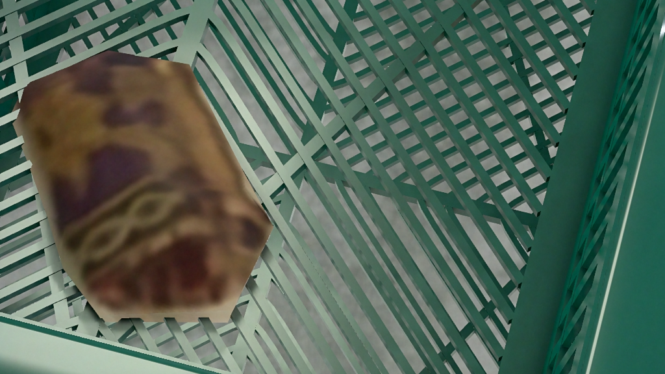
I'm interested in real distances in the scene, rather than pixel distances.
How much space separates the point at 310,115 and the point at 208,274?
0.167 ft

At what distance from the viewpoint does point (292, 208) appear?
78.3 centimetres

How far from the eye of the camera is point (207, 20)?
22.33 inches

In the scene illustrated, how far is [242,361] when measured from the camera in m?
0.758

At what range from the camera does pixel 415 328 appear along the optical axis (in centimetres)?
53.1

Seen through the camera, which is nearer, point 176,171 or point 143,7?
point 176,171

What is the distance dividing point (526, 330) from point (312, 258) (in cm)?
24.9

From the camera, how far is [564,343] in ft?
1.652

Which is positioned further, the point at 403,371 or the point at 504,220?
the point at 504,220

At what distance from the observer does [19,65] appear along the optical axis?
56.1 cm

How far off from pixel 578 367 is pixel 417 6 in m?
0.369

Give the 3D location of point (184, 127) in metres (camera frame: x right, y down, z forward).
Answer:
(-0.033, -0.013, 0.545)

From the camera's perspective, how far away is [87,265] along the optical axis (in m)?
0.531

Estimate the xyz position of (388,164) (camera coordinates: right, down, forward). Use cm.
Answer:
(1.8, -0.7, 79.1)

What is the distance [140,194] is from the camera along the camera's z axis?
0.530 meters

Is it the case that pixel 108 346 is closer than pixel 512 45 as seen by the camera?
Yes

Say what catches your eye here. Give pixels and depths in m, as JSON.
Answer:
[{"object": "green plastic rack", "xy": [593, 195], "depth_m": 0.537}]

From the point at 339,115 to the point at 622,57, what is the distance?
0.221 ft
